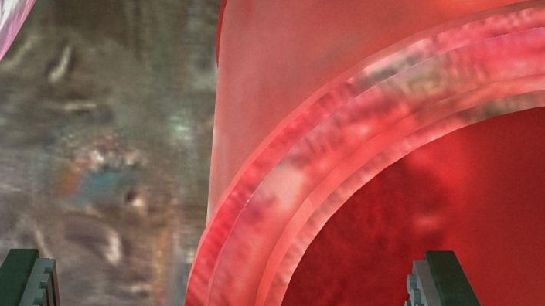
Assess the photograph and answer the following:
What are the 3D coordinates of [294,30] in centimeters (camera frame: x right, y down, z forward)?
(0.4, -2.2, 16.4)

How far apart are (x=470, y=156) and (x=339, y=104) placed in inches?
2.66

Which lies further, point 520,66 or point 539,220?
point 539,220

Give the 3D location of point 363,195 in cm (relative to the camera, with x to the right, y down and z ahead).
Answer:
(1.9, 0.9, 18.9)

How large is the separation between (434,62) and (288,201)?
0.096 feet

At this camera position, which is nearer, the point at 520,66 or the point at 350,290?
the point at 520,66

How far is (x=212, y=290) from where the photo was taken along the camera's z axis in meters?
0.143

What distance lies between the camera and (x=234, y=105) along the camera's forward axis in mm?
172

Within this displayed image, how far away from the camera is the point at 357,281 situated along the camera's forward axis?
19.9 centimetres

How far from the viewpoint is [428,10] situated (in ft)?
0.450

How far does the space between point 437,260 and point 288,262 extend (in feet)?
0.087

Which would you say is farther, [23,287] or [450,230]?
[450,230]

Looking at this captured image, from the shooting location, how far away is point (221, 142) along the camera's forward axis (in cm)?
17.1

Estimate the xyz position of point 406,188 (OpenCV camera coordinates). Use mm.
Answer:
(27, 7, 189)

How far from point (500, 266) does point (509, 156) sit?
0.026 m

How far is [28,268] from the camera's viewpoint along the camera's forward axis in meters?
0.145

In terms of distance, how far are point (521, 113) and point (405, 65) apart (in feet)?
0.217

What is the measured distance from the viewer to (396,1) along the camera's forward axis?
145mm

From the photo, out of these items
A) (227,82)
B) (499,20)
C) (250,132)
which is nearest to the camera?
(499,20)

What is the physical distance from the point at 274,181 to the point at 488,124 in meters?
0.065

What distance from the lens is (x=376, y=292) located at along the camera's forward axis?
200 millimetres

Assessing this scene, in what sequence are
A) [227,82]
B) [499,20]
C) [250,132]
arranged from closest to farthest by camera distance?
[499,20] → [250,132] → [227,82]

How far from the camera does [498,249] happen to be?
0.196 meters
